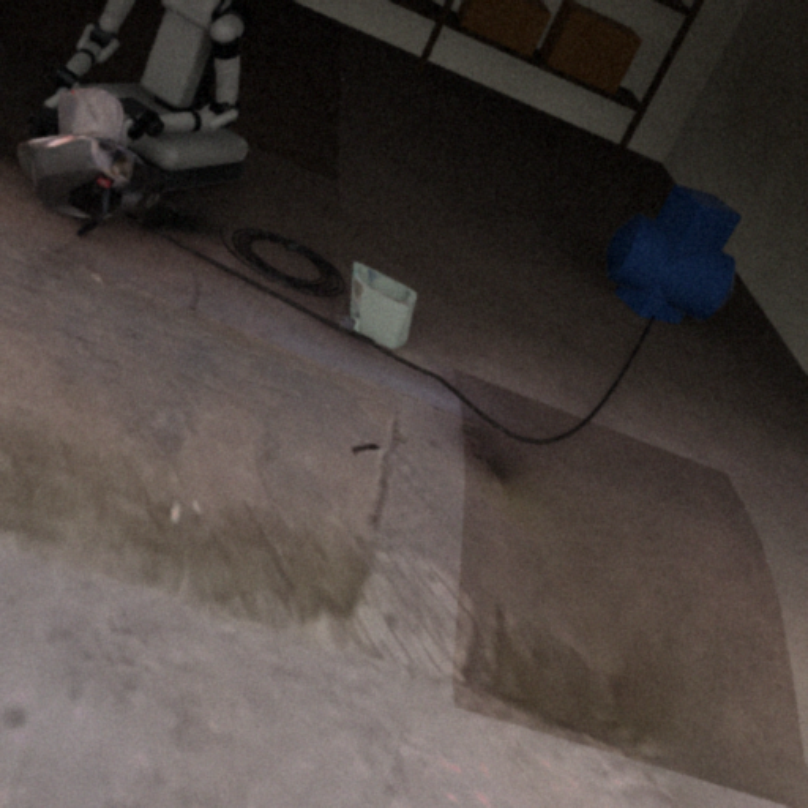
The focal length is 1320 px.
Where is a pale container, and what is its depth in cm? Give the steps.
Location: (385, 299)
Endpoints: (352, 295), (410, 321)
Size in the image = sqrt((410 - 352)^2 + (321 - 295)^2) = 64 px
True size ≈ 20.5 cm
Distance from the camera = focal length * true size / size in the image = 1320 * 20.5 / 64 = 422.8 cm
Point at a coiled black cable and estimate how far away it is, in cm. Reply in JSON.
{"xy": [321, 261], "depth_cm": 443.3}
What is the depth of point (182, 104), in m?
4.359
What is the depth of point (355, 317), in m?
4.036
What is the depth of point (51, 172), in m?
3.661
